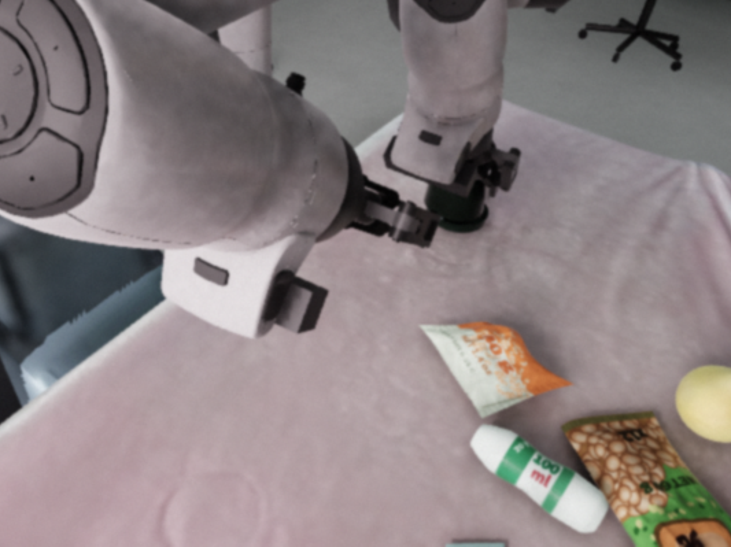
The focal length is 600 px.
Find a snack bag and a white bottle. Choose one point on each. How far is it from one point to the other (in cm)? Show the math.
Snack bag: at (665, 481), depth: about 49.9 cm
White bottle: at (521, 469), depth: about 48.6 cm
Difference across the image: about 12.4 cm
Depth difference = 49.9 - 48.6 = 1.3 cm
Total distance = sqrt(difference across the image^2 + depth difference^2) = sqrt(12.4^2 + 1.3^2) = 12.5 cm
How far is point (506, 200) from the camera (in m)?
0.845
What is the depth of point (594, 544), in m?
0.478
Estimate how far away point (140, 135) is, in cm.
17.2
